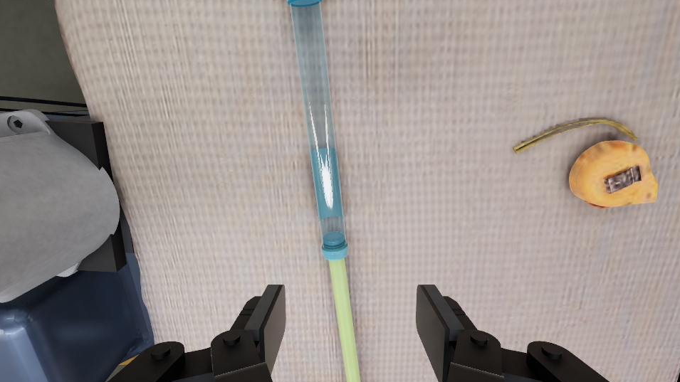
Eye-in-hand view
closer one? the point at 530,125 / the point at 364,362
The point at 530,125 is closer.
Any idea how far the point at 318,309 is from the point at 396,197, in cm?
Looks like 17.8 cm.
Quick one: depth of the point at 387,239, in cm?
About 38.5 cm from the camera.
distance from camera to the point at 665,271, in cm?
Roughly 40.1 cm.
